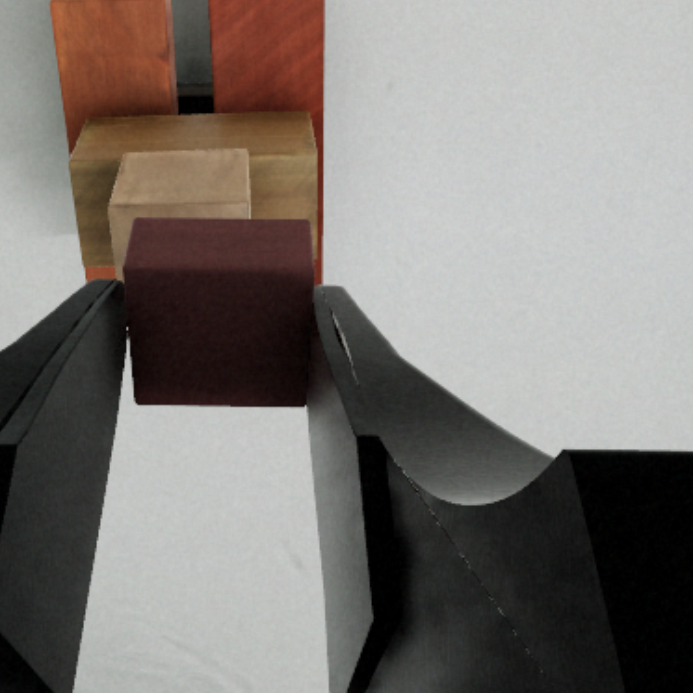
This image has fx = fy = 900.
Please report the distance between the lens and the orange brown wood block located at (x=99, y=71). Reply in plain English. About 22.1 centimeters from the camera.
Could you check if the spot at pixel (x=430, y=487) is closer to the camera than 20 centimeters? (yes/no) Yes.
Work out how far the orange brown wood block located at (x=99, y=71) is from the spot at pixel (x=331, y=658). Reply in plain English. 15.8 centimeters
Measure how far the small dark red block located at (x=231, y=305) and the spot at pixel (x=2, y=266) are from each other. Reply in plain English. ~19.2 centimeters
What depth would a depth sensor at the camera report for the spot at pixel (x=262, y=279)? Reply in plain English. Looks like 13.6 centimeters.
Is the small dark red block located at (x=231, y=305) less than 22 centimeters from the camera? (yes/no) Yes.
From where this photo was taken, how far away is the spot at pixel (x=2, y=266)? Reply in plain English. 30.0 centimeters from the camera.
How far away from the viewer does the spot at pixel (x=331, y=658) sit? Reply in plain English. Roughly 12.7 centimeters.
